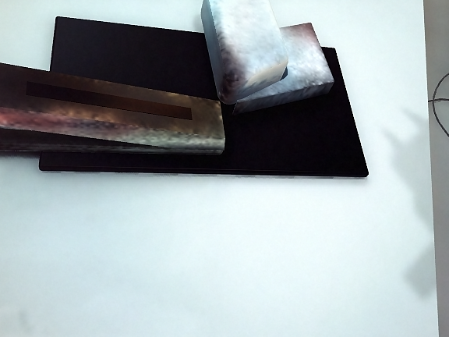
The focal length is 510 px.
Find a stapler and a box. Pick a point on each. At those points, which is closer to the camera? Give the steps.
Stapler: at (44, 97), depth ≈ 24.2 cm
Box: at (306, 66), depth ≈ 33.6 cm
Compare the depths: 24.2 < 33.6
Closer to the camera: stapler
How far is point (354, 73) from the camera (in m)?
0.377
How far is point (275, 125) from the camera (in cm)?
32.0
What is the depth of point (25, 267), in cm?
23.6
